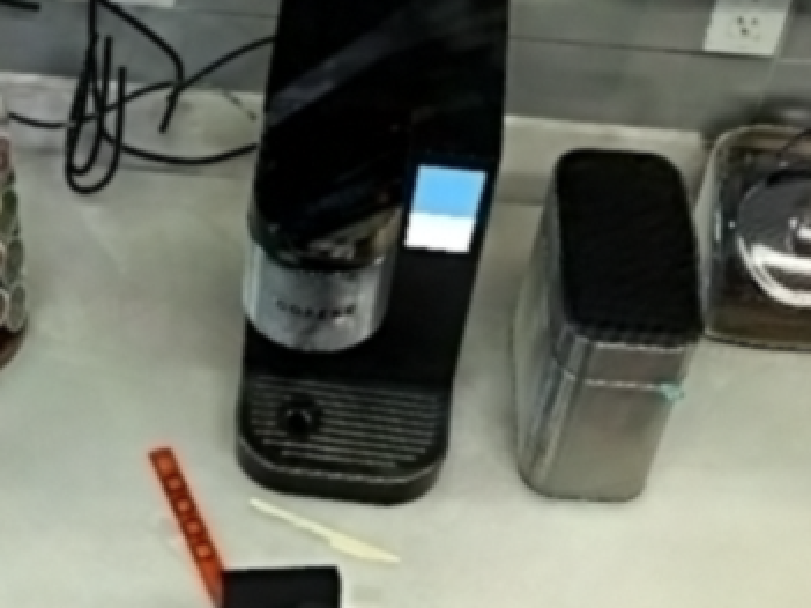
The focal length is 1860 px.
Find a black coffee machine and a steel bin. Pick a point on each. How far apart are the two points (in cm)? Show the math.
Black coffee machine: at (359, 109), depth ≈ 156.6 cm
Steel bin: at (599, 398), depth ≈ 162.7 cm
Offset in the image plane ≈ 32.0 cm
Depth offset = 162.7 - 156.6 = 6.1 cm
Total distance = √(offset in the image plane² + depth offset²) = √(32.0² + 6.1²) = 32.6 cm
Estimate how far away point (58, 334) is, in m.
1.853
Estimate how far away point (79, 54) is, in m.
1.888
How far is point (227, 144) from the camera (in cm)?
194.7
